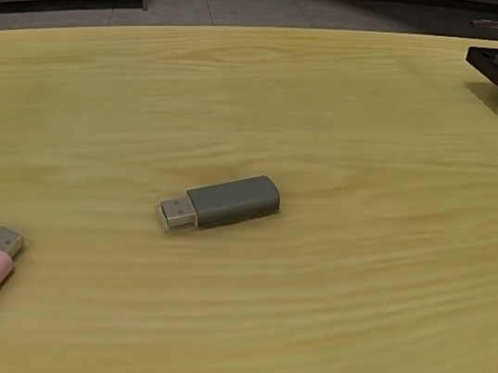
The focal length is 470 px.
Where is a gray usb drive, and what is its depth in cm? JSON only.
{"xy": [214, 206], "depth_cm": 19.4}
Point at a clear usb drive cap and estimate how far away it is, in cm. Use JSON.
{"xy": [10, 244], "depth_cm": 15.8}
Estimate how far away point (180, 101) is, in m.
0.286
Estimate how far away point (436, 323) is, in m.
0.159
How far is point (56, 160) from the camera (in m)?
0.221
